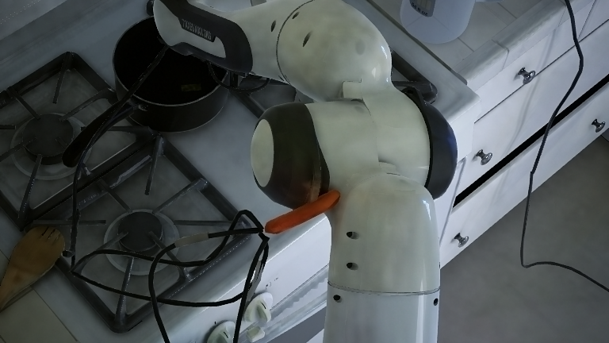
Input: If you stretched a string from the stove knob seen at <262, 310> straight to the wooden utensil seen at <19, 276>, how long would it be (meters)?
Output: 0.36 metres
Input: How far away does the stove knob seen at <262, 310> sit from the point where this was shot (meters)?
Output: 1.75 metres
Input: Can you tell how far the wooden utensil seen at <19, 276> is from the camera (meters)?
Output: 1.68 metres
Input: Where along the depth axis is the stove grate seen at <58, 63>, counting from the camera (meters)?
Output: 1.90 metres
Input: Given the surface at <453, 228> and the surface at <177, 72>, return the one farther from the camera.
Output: The surface at <453, 228>
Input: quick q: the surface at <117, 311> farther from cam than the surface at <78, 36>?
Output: No
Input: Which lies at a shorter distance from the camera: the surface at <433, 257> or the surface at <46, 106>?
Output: The surface at <433, 257>
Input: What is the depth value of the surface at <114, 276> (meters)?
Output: 1.74 metres
